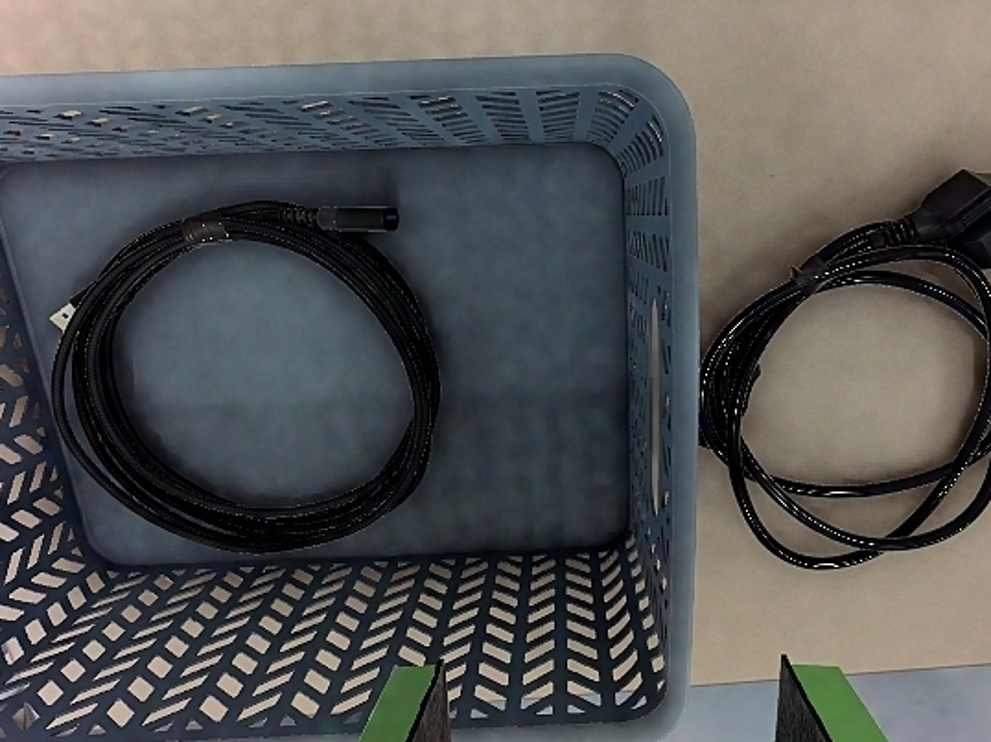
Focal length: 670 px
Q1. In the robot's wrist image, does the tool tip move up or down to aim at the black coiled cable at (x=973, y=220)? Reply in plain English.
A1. It's up.

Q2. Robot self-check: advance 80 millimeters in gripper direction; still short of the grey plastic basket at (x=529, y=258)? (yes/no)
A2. yes

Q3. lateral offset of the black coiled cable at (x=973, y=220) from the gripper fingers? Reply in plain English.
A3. Best guess: 158 millimeters right.

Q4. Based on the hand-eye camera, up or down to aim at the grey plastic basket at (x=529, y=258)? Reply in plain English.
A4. I'd say up.

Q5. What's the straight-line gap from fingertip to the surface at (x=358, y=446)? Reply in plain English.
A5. roughly 248 millimeters

